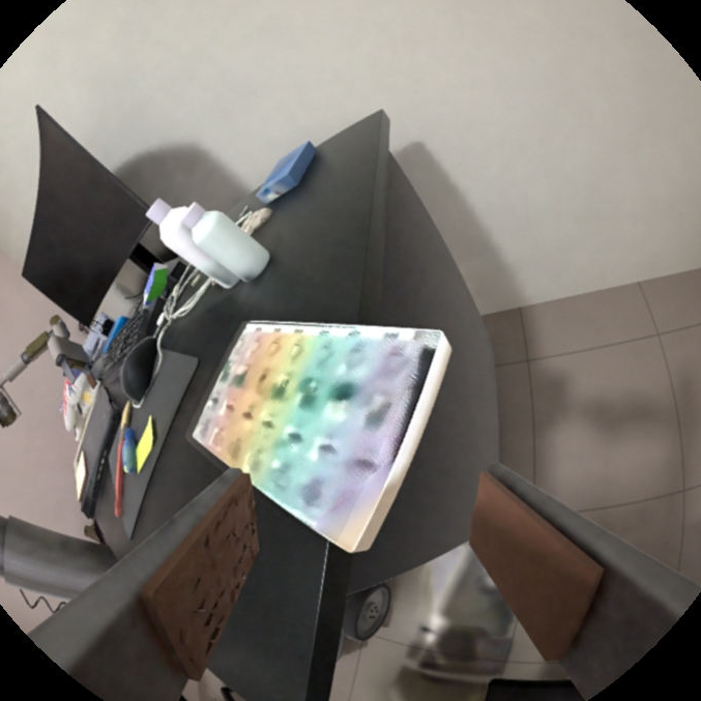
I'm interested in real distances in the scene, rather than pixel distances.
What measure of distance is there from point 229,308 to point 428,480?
29.1cm

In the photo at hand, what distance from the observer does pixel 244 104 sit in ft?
1.394

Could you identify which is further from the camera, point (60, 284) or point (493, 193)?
point (60, 284)

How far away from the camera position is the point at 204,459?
225mm

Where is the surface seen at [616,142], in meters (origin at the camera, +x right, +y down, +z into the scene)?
(0.548, -0.412, 0.332)

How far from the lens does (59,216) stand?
1.578 ft

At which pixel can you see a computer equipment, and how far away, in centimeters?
(60, 250), 57.7 centimeters

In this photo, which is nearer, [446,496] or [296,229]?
[296,229]

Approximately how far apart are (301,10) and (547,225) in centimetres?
69.4

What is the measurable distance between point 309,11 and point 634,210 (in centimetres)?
82.0

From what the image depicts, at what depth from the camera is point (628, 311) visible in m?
0.640

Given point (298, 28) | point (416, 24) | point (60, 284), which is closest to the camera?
point (416, 24)

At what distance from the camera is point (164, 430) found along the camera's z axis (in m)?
0.292

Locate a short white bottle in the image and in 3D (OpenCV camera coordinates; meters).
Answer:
(247, 251), at (-0.107, -0.103, 0.290)

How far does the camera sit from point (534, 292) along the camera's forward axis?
2.658 ft

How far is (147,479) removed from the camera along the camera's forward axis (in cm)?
27.3

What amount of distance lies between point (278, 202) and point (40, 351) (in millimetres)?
1007

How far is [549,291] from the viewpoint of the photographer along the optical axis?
79.0 cm

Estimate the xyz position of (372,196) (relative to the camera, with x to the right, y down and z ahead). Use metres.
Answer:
(0.021, -0.143, 0.254)

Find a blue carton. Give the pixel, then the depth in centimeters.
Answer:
(279,180), 38.6 centimeters
